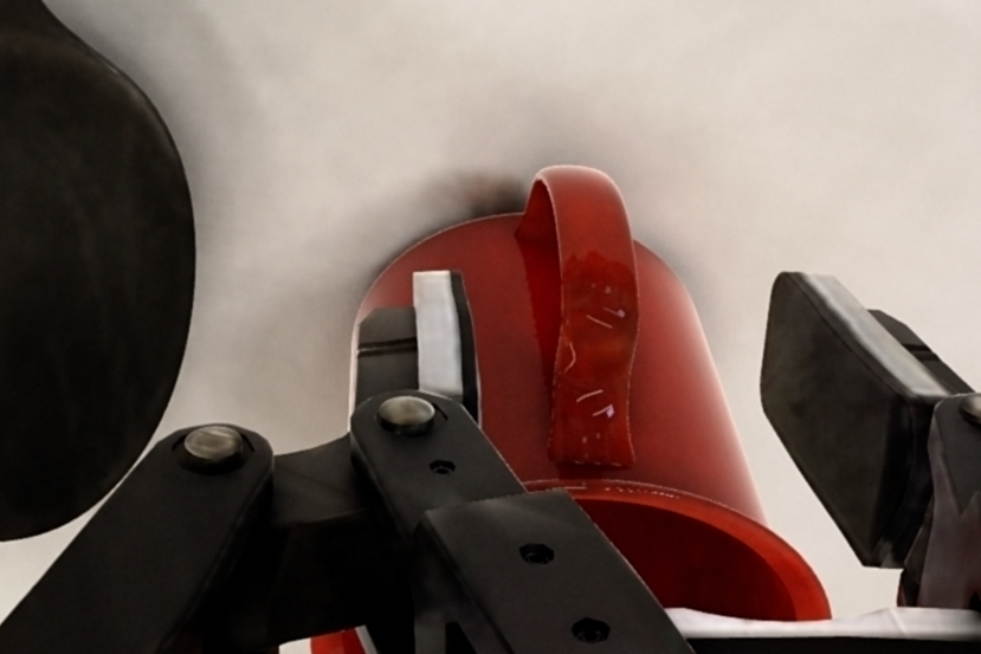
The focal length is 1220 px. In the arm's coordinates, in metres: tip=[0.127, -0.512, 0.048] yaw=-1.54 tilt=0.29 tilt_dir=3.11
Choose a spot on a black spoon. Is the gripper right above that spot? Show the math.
Black spoon: pixel (12, 334)
Spot straight below the gripper: (549, 38)
Error right in the image: about -0.111 m
Error up in the image: about -0.064 m
Image right, in the arm's axes = (cos(yaw), sin(yaw)) = (cos(-1.54), sin(-1.54)) = (0.031, -1.000)
Image up, in the arm's axes = (-sin(yaw), cos(yaw)) = (1.000, 0.031)
Move = error right * image right + error up * image up = -0.111 * (0.031, -1.000) + (-0.064) * (1.000, 0.031) = (-0.067, 0.109) m
Target = tip + move = (0.127, -0.512) + (-0.067, 0.109) = (0.060, -0.403) m
Distance to move = sqrt((-0.067)^2 + 0.109^2) = 0.128 m
Lined up (within 0.02 m)? 0.128 >= 0.02, so no
